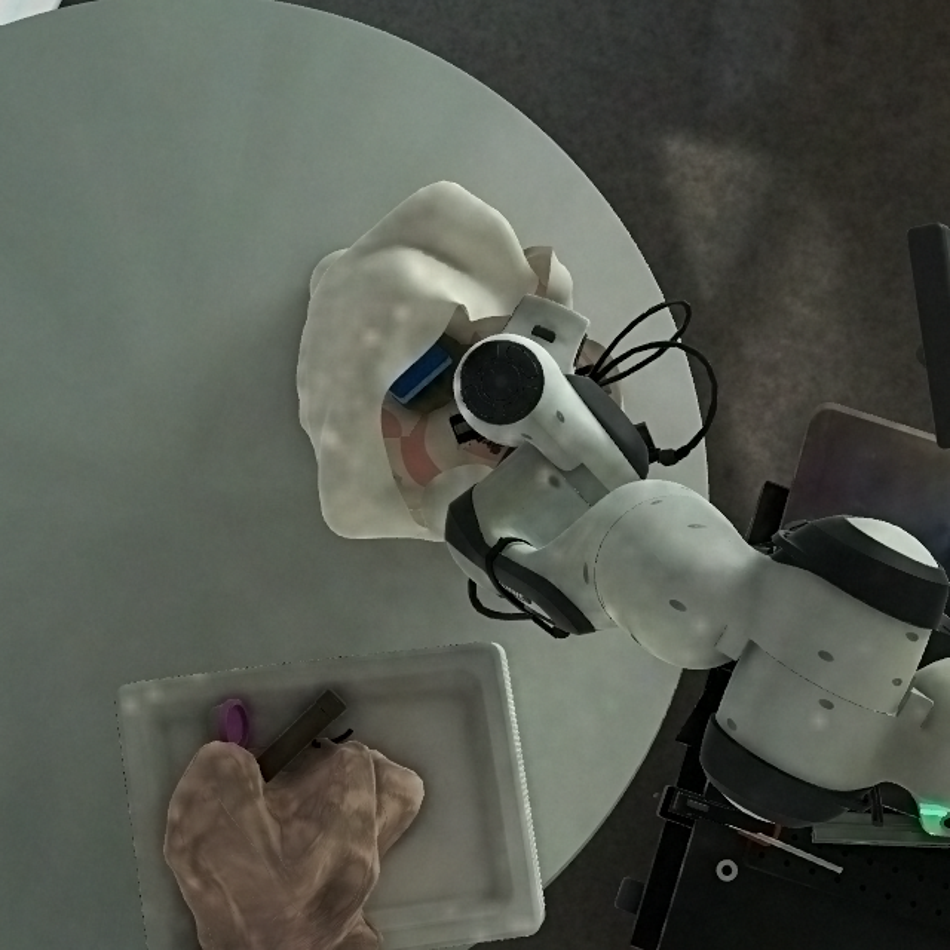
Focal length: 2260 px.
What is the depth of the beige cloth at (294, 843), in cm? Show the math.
Real span ≈ 20.5 cm
Endpoints: (165, 843), (393, 843)
Span in pixels = 393 - 165 = 228 px
Distance = focal length * real span / span in pixels = 2260 * 20.5 / 228 = 203.2 cm
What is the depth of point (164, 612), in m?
2.166
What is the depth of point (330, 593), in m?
2.170
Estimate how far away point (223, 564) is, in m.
2.172
